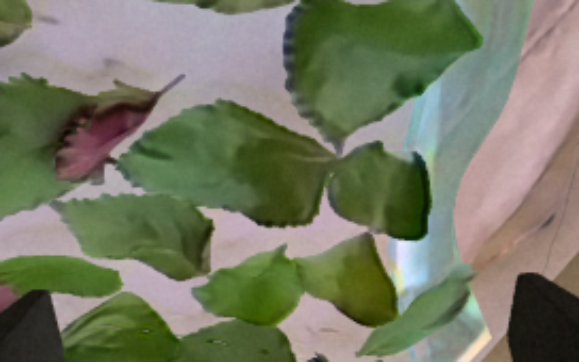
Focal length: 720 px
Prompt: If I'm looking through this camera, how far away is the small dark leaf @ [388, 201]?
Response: roughly 29.5 cm

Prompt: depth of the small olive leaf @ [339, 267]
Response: roughly 34.0 cm

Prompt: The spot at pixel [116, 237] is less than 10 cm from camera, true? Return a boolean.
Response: false

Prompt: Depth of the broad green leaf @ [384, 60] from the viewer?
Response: roughly 23.1 cm

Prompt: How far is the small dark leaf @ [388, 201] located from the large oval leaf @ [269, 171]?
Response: roughly 5.0 cm

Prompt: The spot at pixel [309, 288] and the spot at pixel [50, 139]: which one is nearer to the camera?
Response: the spot at pixel [50, 139]

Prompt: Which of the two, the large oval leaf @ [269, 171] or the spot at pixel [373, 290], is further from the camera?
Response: the spot at pixel [373, 290]

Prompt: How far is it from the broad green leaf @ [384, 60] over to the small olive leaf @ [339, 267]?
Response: roughly 13.5 cm

